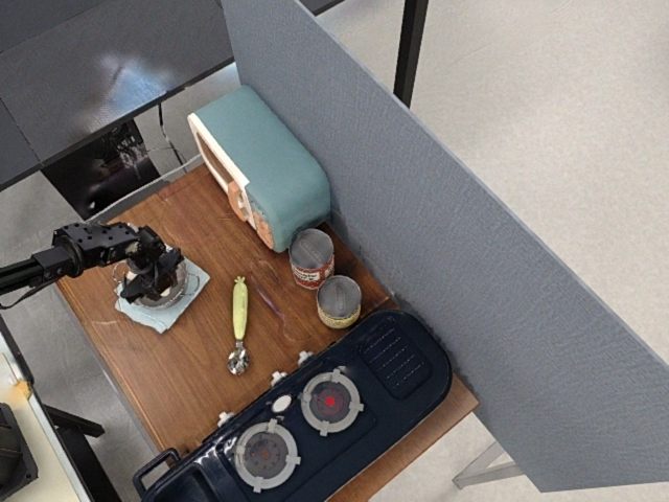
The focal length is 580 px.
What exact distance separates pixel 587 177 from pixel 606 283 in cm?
34.8

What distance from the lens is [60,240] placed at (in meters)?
0.66

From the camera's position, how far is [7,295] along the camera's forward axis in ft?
5.40

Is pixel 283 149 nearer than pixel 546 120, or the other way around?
pixel 283 149

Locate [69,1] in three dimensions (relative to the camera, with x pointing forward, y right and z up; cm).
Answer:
(110.9, -50.2, 47.3)

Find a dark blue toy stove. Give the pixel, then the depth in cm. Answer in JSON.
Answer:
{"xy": [395, 361], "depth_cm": 83.4}

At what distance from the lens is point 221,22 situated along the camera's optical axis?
108.5cm

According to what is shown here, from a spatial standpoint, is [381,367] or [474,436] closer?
[381,367]

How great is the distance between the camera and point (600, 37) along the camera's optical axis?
201.3 cm

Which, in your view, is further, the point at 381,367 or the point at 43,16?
the point at 43,16

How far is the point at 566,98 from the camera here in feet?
6.26

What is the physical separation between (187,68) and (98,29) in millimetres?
197

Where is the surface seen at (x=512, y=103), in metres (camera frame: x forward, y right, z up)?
(1.902, 0.580, 0.481)

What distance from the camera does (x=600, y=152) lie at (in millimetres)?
1823

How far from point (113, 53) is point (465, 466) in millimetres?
1216

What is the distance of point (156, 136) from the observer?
186.0cm

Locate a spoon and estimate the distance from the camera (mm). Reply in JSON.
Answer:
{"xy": [240, 294], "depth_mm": 901}

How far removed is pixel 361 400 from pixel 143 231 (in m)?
0.37

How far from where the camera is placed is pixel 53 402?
1.52 m
